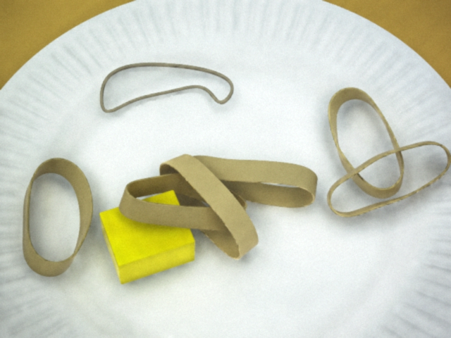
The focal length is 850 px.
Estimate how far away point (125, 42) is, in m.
0.405
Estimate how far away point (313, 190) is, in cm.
36.1
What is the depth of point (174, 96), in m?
0.403
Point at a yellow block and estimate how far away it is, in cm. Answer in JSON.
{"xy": [131, 242], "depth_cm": 33.9}
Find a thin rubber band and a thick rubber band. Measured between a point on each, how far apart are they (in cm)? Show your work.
Thin rubber band: at (227, 79), depth ≈ 40.5 cm
Thick rubber band: at (65, 172), depth ≈ 36.9 cm
Gap in the image plane ≈ 8.3 cm
Depth gap = 40.5 − 36.9 = 3.6 cm
Distance = √(gap in the image plane² + depth gap²) = √(8.3² + 3.6²) = 9.0 cm
